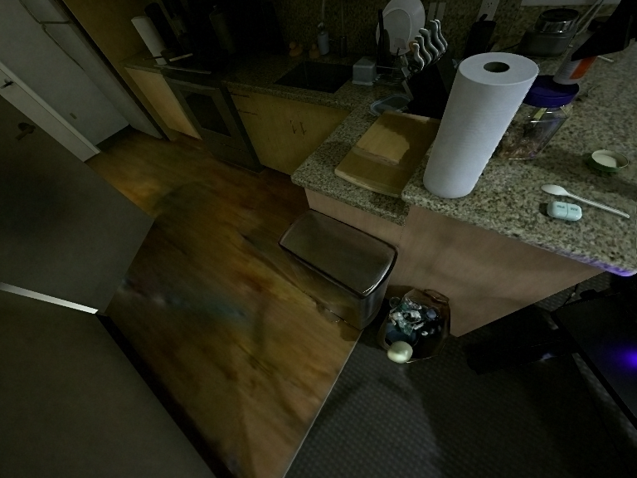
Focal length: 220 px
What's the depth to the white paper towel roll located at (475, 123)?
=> 44.2 centimeters
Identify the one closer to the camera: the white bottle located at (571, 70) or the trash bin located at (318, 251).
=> the white bottle
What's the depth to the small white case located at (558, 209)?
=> 52.3 centimeters
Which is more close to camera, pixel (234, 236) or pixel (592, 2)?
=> pixel (592, 2)
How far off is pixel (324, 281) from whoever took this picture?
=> 96.4 centimeters
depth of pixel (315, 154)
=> 98.2 centimeters
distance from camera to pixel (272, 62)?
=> 164.9 centimeters
